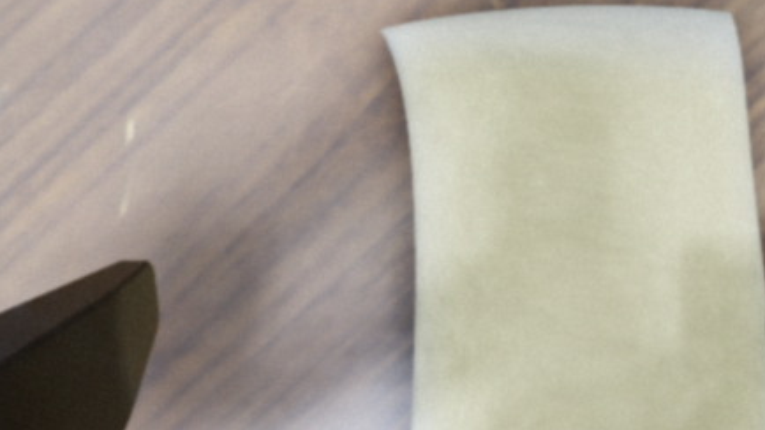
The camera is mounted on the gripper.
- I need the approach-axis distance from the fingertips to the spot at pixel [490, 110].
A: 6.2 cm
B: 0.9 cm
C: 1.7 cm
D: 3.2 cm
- A
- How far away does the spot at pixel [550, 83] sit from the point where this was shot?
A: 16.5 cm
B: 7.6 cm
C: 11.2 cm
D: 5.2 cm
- A
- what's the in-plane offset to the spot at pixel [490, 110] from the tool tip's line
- 1.0 cm right, 1.0 cm up
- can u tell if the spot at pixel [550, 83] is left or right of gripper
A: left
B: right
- B
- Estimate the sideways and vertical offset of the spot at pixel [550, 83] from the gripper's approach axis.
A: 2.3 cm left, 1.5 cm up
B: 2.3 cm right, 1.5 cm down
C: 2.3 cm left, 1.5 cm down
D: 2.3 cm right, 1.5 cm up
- D
